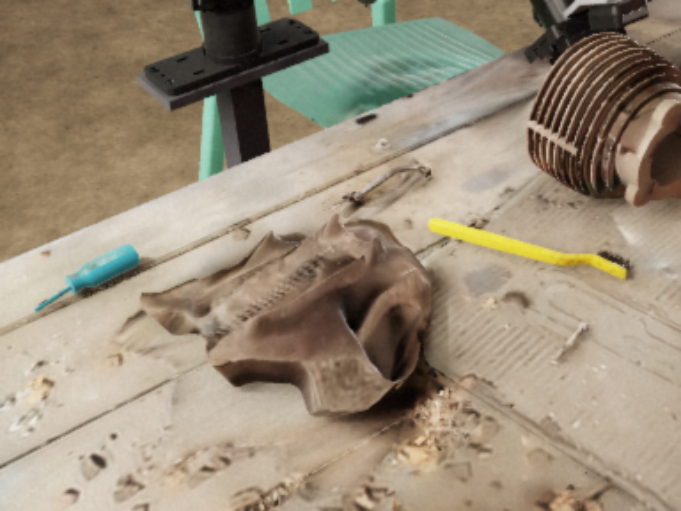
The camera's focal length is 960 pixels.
measured depth of the finned engine cylinder at pixel 596,112: 79.4 centimeters
depth reading for pixel 602,329: 72.7 centimeters
the brown rag at pixel 273,318 observed depth: 71.6 centimeters
est. distance the finned engine cylinder at pixel 596,112 to the brown rag at pixel 273,318: 32.0 centimeters
pixel 472,295 vs pixel 442,36 closest: pixel 472,295
pixel 571,66 range from camera: 81.6 centimeters
